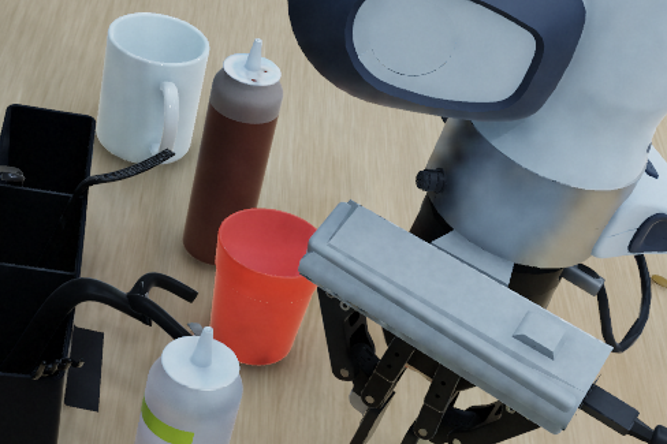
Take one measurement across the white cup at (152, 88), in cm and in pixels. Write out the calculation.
Physical size ~ 7.5 cm
Endpoints: (101, 83), (200, 94)
Size in the image = sqrt((200 - 101)**2 + (94 - 83)**2) = 100 px
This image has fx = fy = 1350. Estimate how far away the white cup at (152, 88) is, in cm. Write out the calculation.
Depth = focal length * physical size / size in the image = 1350 * 7.5 / 100 = 101.2 cm
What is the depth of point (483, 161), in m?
0.57
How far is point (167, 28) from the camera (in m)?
1.05
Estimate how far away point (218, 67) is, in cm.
118.6
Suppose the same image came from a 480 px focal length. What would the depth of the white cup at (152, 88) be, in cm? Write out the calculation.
Depth = focal length * physical size / size in the image = 480 * 7.5 / 100 = 36.0 cm
